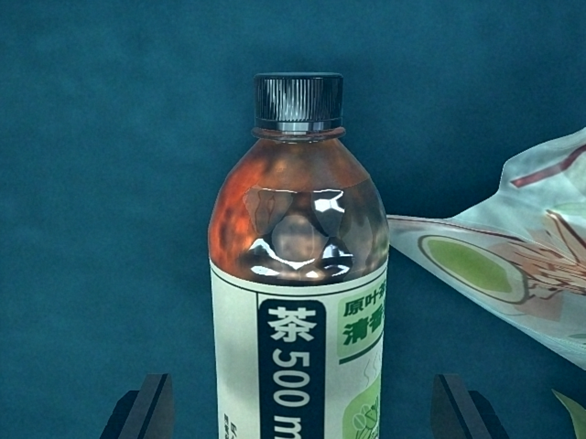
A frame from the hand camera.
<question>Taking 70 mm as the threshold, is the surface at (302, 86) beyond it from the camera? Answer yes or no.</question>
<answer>yes</answer>
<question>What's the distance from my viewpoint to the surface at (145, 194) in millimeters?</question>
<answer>roughly 216 mm</answer>
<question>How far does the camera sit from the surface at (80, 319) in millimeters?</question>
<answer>roughly 235 mm</answer>
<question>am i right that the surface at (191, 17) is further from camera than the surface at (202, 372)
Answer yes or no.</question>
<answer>no</answer>
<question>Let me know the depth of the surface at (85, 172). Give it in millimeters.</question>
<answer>roughly 212 mm</answer>
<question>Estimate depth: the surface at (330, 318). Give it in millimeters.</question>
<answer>roughly 163 mm</answer>
